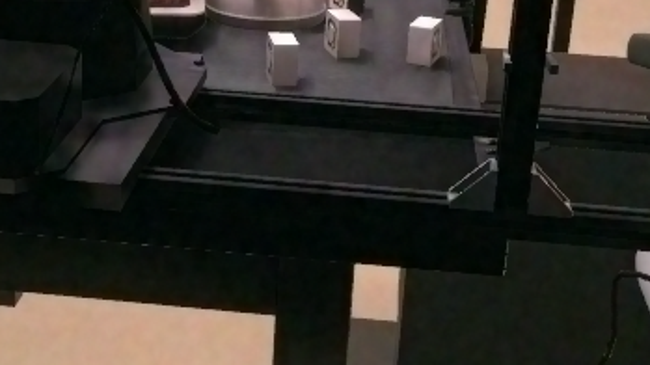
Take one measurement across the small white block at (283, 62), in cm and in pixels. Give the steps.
Physical size ≈ 4.4 cm
Edges: (283, 33), (283, 85)
Apparent size = 85 − 33 = 52 px
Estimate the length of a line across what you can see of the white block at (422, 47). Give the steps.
Physical size ≈ 4.6 cm
Edges: (421, 66), (426, 17)
Apparent size = √((426 − 421)² + (66 − 17)²) = 49 px
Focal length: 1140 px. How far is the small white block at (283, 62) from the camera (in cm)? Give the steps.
Distance = focal length × physical size / apparent size = 1140 × 4.4 / 52 = 96.5 cm
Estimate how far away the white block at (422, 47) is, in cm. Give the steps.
Distance = focal length × physical size / apparent size = 1140 × 4.6 / 49 = 107.0 cm
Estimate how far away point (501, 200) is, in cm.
68.2
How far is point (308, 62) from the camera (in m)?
1.015
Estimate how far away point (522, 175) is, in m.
0.676
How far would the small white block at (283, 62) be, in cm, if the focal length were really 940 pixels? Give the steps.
Distance = focal length × physical size / apparent size = 940 × 4.4 / 52 = 79.5 cm
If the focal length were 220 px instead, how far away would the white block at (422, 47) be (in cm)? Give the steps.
Distance = focal length × physical size / apparent size = 220 × 4.6 / 49 = 20.7 cm
